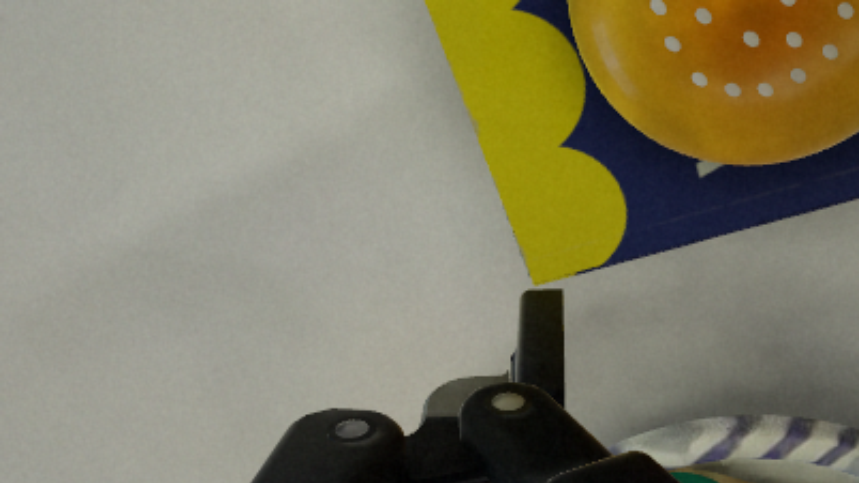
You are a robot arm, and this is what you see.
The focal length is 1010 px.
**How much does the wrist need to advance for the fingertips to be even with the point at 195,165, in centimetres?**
9.9 centimetres or so.

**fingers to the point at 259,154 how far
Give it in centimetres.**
Around 14.8 centimetres, I'd say.

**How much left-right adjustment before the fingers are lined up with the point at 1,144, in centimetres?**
Probably 18.0 centimetres to the left.

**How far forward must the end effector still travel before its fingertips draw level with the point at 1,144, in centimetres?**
10.1 centimetres in the pointing direction.

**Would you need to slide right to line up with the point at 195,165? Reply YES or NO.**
NO

